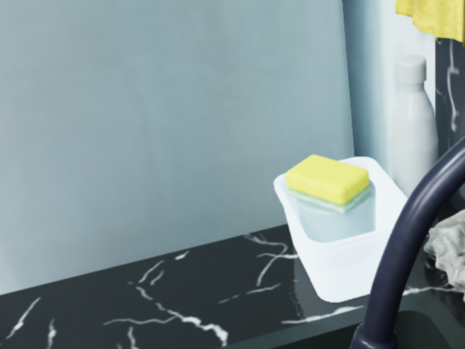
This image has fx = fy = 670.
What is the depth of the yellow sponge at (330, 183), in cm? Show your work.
Physical size: about 8.1 cm
Edges: (289, 169), (366, 195)
Apparent size = sqrt((366 - 289)^2 + (195 - 169)^2) = 81 px
Depth = focal length * physical size / apparent size = 670 * 8.1 / 81 = 67.0 cm
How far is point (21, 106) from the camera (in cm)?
78.3
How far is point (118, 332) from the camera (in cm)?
63.8
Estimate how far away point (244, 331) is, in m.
0.624
